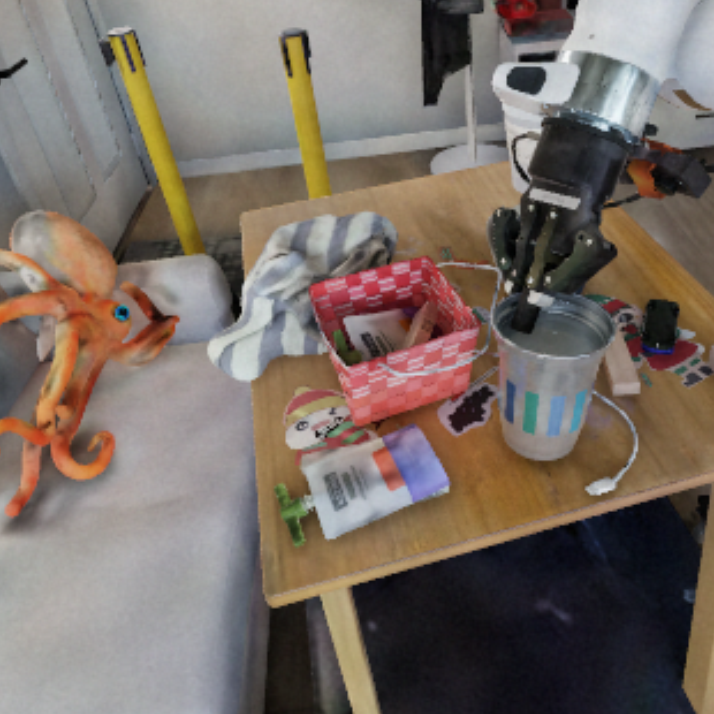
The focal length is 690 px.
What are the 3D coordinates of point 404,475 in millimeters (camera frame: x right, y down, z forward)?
(46, 88, 589)

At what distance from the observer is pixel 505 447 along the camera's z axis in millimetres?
617

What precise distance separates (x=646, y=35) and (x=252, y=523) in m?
1.079

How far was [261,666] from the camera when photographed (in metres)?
1.383

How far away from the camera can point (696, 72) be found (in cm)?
49.5

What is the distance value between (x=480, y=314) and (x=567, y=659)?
1.811ft

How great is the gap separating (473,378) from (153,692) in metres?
0.704

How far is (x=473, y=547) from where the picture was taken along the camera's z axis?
56.5cm

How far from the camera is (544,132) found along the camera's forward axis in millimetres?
531

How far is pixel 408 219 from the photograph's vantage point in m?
0.925

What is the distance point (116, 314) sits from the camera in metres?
1.517

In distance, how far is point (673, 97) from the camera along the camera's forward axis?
0.551 meters

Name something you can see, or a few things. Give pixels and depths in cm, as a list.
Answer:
- snack packet (342,507): 58.3 cm
- silver container (549,395): 53.8 cm

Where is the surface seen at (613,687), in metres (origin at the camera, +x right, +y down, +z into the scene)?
(0.358, 0.425, 0.978)
